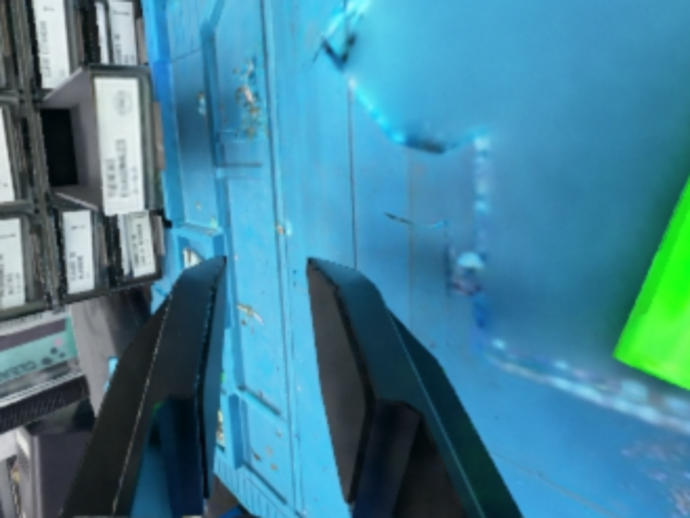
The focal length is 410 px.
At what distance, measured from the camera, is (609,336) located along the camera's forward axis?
10.4 cm

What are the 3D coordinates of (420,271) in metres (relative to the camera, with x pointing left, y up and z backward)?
(-0.018, -0.002, -0.128)

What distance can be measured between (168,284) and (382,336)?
19.5 centimetres

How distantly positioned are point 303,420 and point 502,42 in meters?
0.15

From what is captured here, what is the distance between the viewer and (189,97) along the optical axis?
18.2 centimetres

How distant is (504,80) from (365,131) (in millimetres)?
38

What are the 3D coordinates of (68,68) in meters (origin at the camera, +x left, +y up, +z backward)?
(0.133, 0.092, -0.159)

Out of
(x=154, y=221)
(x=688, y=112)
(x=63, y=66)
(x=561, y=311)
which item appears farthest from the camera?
(x=154, y=221)

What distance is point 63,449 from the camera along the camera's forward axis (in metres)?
0.33

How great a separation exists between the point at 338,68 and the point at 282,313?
0.318 feet

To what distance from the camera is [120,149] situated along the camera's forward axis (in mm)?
112

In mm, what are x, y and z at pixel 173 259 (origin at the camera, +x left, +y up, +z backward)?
(101, 0, -217)

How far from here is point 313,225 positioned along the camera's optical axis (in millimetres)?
150

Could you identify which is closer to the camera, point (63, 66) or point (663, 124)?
point (663, 124)

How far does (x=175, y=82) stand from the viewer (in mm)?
188

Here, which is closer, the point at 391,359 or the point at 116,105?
the point at 391,359

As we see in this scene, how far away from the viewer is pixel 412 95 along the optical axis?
11.5 cm

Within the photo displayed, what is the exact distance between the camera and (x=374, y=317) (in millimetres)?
73

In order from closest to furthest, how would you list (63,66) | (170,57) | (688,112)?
(688,112)
(63,66)
(170,57)

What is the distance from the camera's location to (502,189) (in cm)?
10.8

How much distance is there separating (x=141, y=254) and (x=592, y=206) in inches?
7.78

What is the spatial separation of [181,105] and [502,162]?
0.15 metres

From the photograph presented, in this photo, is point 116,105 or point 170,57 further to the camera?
point 170,57
